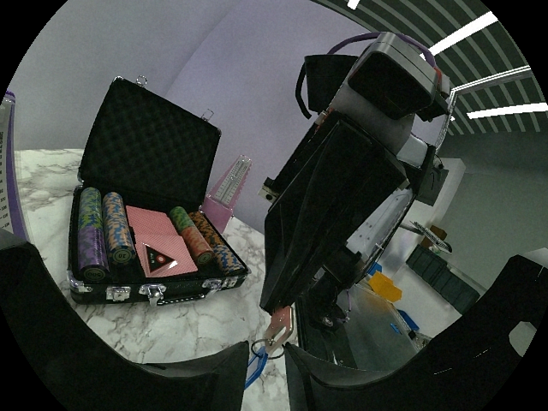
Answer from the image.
> To grab the playing card at pixel 165,224, do I steer left or right?
left
> does the gripper need to shift right to line up with the black poker case at pixel 156,138
no
> Does the TCP fall short of the black poker case at pixel 156,138 after 700 mm along its heading?
no
> Tell me how far into the scene the playing card at pixel 165,224 sits, measured from the camera. (in mm) Number only.
335
